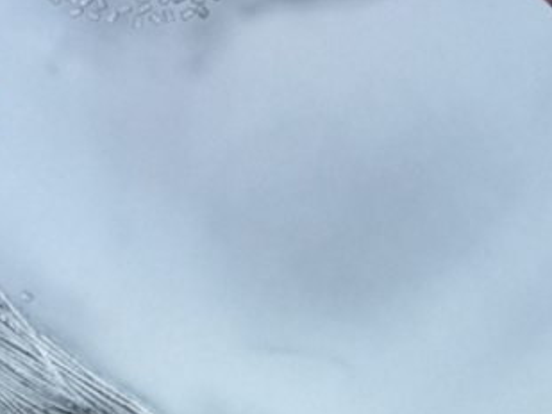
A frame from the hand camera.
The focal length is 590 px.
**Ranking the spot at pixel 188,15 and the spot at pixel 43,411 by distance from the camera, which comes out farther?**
the spot at pixel 43,411

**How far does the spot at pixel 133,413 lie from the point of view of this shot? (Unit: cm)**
20.5 cm

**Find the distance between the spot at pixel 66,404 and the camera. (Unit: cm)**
20.0 cm

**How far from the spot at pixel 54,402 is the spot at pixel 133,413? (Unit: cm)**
2.9 cm

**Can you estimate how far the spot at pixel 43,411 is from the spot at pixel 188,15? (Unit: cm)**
14.9 cm

